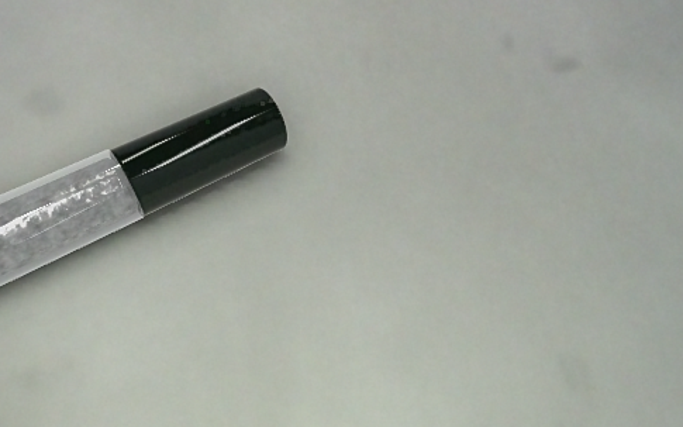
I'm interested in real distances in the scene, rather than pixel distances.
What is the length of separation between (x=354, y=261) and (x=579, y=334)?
5.2cm

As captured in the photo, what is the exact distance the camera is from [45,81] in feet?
0.398

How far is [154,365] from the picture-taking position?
102 mm

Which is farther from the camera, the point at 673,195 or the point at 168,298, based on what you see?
the point at 673,195

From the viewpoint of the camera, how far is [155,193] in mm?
104

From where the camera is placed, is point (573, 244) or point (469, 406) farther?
point (573, 244)

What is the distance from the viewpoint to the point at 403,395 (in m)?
0.109

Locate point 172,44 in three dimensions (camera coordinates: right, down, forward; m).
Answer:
(-0.040, -0.040, 0.132)

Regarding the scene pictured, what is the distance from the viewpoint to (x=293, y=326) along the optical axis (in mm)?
110

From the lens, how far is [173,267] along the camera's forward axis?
11.0 cm

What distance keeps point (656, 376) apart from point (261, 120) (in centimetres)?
10.1

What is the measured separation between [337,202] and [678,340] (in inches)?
3.24

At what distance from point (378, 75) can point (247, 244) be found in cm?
5.6

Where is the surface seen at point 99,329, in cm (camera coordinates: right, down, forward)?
(-4.6, 2.2, 10.2)

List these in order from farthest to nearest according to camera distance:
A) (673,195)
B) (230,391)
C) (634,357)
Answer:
(673,195), (634,357), (230,391)

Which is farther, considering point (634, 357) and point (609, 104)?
point (609, 104)

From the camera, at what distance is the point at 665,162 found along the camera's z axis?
0.486 ft

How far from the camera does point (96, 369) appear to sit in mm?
99

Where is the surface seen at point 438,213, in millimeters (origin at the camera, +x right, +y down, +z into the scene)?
(22, 0, 128)

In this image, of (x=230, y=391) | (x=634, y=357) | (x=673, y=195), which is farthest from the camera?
(x=673, y=195)

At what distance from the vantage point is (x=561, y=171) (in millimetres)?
140

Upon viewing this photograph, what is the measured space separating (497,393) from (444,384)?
0.011 metres

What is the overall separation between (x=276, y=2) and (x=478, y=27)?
5.5 cm
